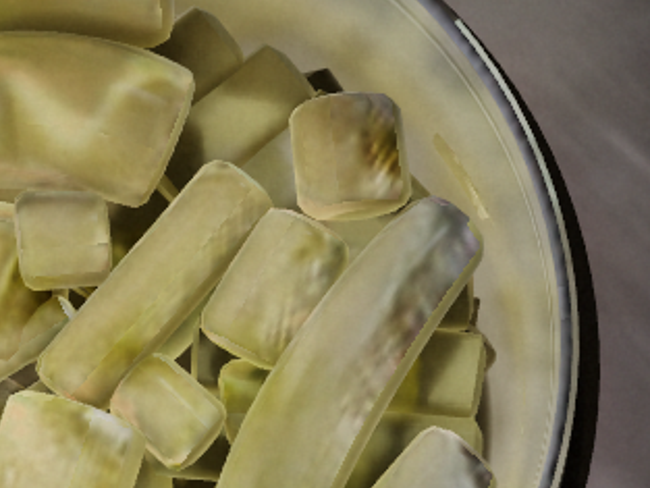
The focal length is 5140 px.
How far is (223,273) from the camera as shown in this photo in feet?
2.163

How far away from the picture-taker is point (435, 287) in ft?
2.144

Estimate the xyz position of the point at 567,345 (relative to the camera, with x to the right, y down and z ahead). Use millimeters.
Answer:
(29, 12, 618)

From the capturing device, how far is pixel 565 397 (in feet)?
2.023

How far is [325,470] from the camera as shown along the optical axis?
647 mm

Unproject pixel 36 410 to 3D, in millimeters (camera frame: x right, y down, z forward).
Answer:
(-36, 21, 646)

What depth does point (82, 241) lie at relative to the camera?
65.3 centimetres

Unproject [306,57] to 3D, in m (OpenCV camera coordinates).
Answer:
(-0.003, -0.026, 0.701)

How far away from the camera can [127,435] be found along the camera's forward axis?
0.647 m

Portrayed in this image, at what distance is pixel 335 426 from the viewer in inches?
25.46

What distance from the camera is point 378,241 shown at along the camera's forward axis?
0.656 meters

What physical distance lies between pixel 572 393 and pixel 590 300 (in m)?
0.019

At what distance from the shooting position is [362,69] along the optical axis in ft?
2.248
